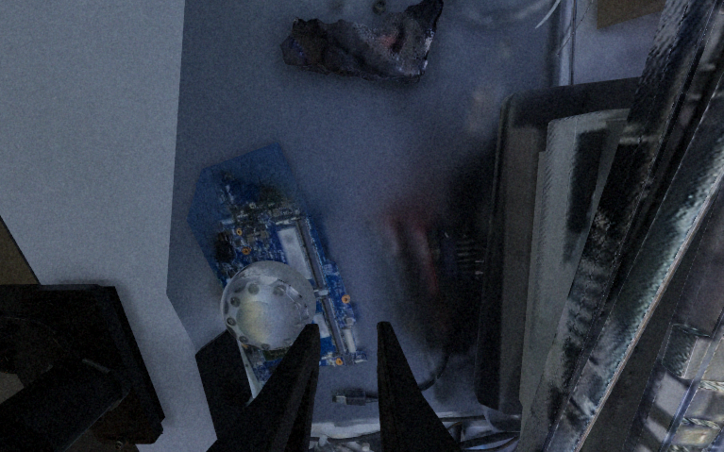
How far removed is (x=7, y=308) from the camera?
0.224 metres

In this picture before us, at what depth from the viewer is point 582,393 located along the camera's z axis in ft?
0.295

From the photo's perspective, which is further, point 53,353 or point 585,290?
point 53,353

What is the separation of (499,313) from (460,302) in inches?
2.17

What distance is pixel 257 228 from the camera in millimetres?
204

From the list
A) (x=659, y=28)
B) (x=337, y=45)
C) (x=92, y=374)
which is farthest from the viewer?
(x=92, y=374)

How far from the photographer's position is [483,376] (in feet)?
0.592

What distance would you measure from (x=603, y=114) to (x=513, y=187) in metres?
0.061

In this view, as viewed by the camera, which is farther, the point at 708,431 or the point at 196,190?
the point at 196,190

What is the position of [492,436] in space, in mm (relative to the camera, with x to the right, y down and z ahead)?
(138, 224, 251)

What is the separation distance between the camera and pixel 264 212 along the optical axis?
19.9 centimetres

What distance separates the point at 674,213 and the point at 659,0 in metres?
0.158

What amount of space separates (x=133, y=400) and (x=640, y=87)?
1.408 feet

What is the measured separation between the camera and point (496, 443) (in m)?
0.265

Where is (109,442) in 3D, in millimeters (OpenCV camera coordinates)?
(-286, 245, 265)

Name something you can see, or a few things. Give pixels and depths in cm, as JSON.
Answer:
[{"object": "blue motherboard", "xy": [270, 213], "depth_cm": 19.9}, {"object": "black usb cable", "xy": [347, 395], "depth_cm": 25.4}]

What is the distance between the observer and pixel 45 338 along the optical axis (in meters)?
0.223

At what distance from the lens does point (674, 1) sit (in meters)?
0.062
